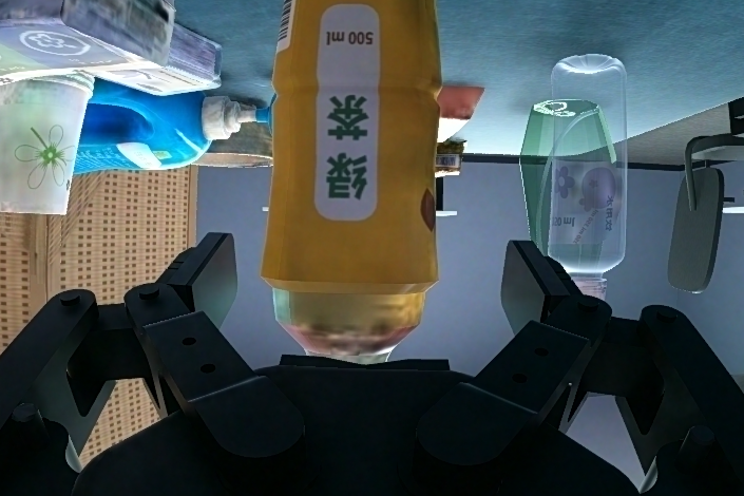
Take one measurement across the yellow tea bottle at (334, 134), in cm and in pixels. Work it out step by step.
Physical size ≈ 5.5 cm
Opposite edges: (272, 133), (437, 136)
Size in the image = √((437 − 272)² + (136 − 133)²) = 165 px
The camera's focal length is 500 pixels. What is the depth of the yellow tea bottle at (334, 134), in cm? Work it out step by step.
Distance = focal length × physical size ÷ size in the image = 500 × 5.5 ÷ 165 = 16.7 cm
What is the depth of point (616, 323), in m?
0.103
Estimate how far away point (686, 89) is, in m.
0.359
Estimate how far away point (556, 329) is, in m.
0.085
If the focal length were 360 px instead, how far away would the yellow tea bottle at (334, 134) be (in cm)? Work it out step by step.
Distance = focal length × physical size ÷ size in the image = 360 × 5.5 ÷ 165 = 12.0 cm
